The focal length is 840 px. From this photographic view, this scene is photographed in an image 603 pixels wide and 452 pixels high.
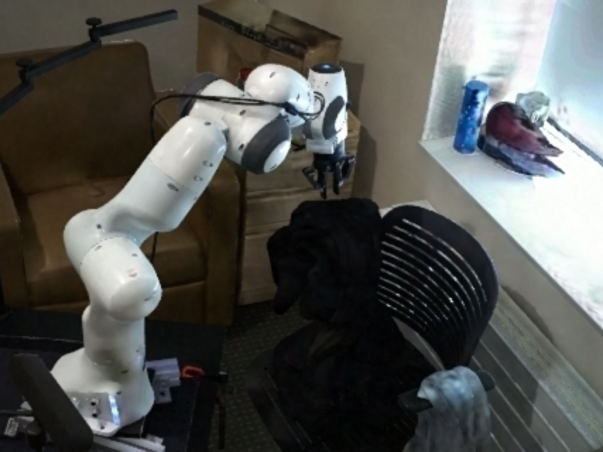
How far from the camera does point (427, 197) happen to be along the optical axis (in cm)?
269.8

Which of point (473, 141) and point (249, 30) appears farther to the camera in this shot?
point (249, 30)

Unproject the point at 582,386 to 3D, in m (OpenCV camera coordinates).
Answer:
(0.692, 0.394, 2.077)

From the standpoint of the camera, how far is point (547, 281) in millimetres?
2181

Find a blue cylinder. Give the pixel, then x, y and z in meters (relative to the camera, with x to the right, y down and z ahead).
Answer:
(469, 105), at (0.504, -0.362, 2.526)

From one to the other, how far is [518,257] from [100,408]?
4.027ft

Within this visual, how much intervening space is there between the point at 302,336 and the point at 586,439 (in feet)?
2.393

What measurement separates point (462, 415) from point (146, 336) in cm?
72.7

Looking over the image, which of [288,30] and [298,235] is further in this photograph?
[288,30]

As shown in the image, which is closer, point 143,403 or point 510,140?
point 143,403

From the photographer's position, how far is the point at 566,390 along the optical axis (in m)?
2.041

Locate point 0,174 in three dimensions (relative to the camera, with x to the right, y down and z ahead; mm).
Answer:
(-901, -154, 2513)

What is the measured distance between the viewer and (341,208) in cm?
201.3

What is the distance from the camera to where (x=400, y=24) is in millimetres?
2692

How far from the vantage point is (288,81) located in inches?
58.80

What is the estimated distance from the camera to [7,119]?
8.999 ft

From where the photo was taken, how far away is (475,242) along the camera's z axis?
2.026 meters

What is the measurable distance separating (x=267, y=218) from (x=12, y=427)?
1.409m

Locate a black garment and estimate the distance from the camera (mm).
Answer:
[345,304], 2002 mm

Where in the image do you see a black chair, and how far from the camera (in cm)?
[458,349], 201.4 cm
